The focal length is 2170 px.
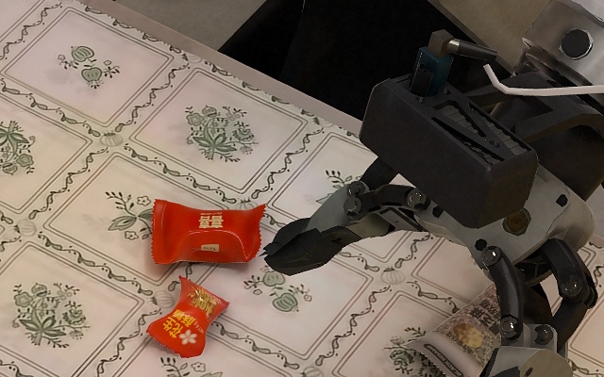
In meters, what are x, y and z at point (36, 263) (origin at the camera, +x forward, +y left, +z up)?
(1.265, 0.155, -0.044)

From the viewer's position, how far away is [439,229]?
0.95 m

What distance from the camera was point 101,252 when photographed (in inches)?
50.08

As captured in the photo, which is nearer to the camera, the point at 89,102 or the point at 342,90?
the point at 89,102

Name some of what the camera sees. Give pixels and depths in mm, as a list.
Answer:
- red wrapped candy (191,309): 1219 mm
- red snack pack (202,233): 1248 mm

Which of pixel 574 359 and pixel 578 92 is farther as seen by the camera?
pixel 574 359

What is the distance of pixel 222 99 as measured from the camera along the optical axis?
136.2 cm

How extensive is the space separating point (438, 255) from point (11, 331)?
25.3 cm

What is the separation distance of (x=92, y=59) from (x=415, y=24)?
1.618ft

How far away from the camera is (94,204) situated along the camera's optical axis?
1.30 m

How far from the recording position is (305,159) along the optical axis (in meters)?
1.33

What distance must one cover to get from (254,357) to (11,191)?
194 mm

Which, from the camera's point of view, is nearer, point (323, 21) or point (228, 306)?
point (228, 306)

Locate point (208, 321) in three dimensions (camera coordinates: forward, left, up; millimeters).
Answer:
(1222, 53, -75)

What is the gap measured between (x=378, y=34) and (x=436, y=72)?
1.00 meters

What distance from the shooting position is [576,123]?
34.80 inches

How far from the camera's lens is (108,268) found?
1264 mm

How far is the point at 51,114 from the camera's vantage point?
1.35m
